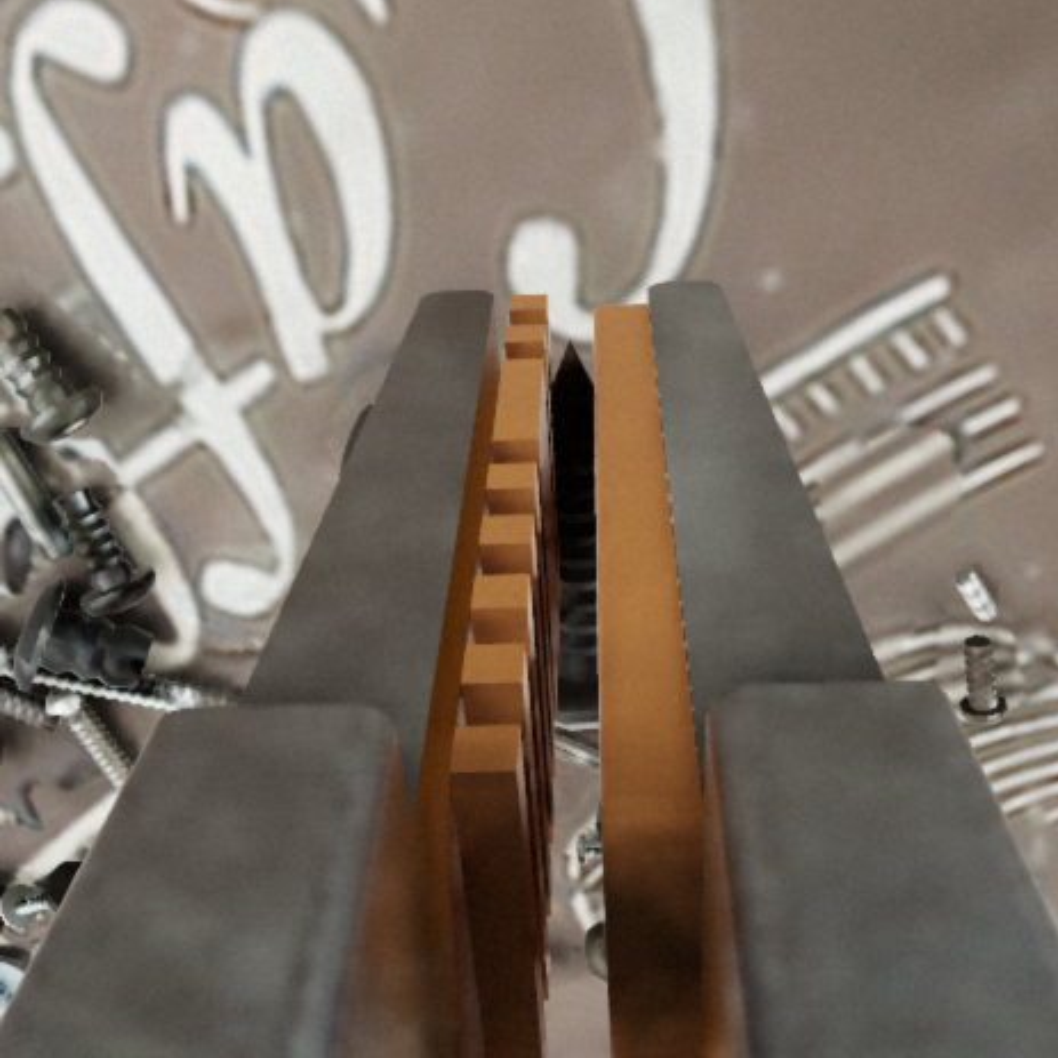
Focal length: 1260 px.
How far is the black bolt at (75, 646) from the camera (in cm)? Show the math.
True size ~ 1.4 cm
Opposite edges: (23, 627), (141, 671)
Size in pixels = sqrt((141 - 23)**2 + (671 - 627)**2) = 126 px
Depth = focal length * true size / size in pixels = 1260 * 1.4 / 126 = 14.0 cm
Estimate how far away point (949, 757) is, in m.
0.031
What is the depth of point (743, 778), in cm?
3.1
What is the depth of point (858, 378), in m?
0.123
